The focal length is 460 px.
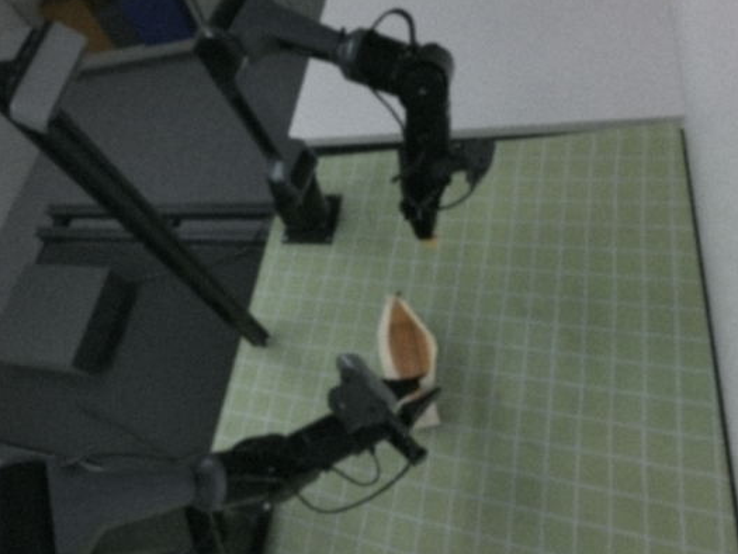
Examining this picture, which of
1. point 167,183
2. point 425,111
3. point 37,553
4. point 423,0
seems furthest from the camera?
point 167,183

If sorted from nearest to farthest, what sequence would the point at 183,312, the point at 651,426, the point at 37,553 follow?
the point at 37,553
the point at 651,426
the point at 183,312

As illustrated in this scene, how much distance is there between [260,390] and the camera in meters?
0.797

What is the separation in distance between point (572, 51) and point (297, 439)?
3.206 ft

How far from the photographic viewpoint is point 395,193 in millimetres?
962

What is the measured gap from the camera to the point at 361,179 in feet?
3.262

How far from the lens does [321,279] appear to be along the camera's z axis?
0.891 metres

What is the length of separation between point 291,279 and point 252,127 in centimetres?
29.9

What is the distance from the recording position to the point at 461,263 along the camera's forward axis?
2.822 feet

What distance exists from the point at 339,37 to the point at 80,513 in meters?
0.557

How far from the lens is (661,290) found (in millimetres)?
784

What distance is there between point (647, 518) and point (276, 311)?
64.3 centimetres

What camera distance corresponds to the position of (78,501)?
32.4 cm

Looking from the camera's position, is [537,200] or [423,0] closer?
[537,200]

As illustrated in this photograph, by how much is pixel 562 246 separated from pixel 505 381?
0.261 m

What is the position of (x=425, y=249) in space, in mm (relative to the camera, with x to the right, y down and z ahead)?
(98, -47, 887)

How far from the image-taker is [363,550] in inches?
25.62

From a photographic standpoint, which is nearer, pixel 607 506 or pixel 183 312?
pixel 607 506

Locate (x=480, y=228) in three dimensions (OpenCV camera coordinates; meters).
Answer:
(0.195, -0.084, 0.890)

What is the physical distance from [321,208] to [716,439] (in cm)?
69.5

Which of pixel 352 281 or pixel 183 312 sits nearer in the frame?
pixel 352 281

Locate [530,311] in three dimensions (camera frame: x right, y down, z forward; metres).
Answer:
(0.258, 0.061, 0.797)

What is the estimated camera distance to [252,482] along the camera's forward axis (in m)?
0.441
